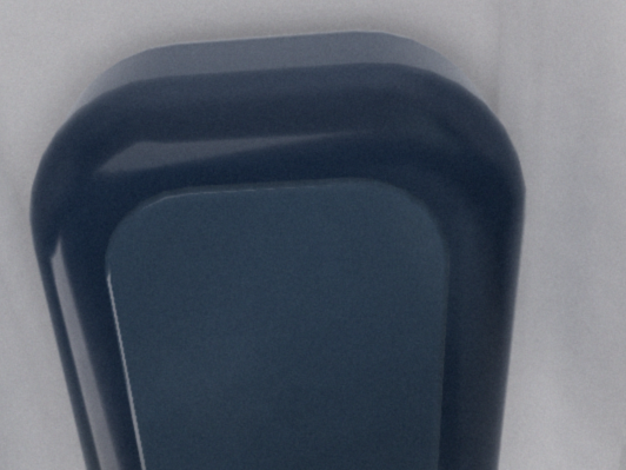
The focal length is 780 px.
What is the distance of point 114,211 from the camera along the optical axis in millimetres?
69

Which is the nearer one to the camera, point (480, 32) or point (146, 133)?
point (146, 133)

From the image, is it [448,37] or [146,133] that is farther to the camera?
[448,37]

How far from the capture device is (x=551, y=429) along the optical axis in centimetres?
10.4

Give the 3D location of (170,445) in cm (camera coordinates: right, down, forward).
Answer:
(-1.5, 2.2, 8.2)

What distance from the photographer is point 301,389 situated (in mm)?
79

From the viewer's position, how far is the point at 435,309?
7.5cm

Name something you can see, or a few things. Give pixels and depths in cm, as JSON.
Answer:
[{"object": "small dark blue case", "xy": [193, 216], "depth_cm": 6.9}]

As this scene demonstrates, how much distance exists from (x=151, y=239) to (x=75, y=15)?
0.099ft

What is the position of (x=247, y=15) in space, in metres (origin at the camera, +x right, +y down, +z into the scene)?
(-0.007, -0.024, 0.085)

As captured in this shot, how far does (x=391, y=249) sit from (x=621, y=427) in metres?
0.035

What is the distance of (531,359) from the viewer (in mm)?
105

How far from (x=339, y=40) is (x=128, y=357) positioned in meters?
0.037

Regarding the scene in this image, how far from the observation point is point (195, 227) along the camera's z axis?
69 mm

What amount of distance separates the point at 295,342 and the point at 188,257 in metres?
0.014

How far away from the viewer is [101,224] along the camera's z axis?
0.227 ft

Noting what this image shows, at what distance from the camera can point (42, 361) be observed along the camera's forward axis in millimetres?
103
